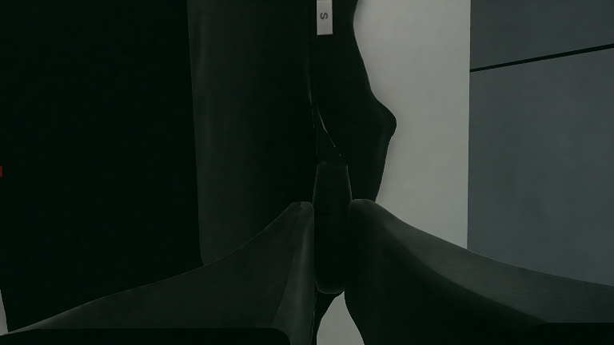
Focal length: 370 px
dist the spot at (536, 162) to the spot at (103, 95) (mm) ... 414
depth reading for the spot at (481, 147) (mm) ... 478
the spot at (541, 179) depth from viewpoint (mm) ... 396
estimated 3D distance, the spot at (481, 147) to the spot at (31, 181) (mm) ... 470
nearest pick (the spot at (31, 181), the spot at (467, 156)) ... spot at (31, 181)
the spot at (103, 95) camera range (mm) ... 223
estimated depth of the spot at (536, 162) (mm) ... 401
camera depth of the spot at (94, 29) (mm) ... 218
